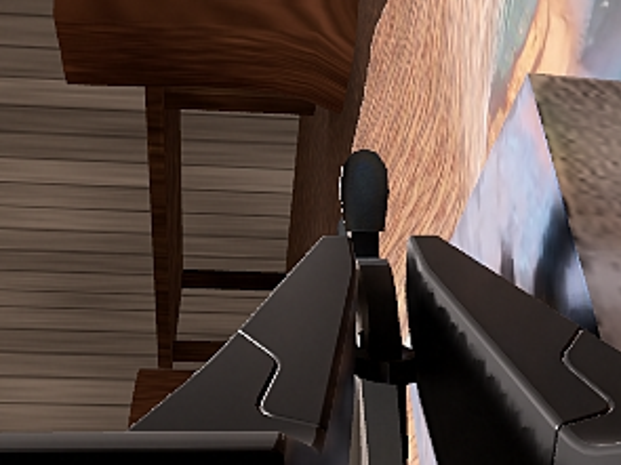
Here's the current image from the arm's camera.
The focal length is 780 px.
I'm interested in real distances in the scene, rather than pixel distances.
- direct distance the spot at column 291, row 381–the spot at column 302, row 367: 0.3 cm.
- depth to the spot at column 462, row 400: 8.4 cm.
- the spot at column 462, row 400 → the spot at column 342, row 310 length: 1.6 cm.
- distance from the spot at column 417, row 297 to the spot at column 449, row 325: 1.4 cm.
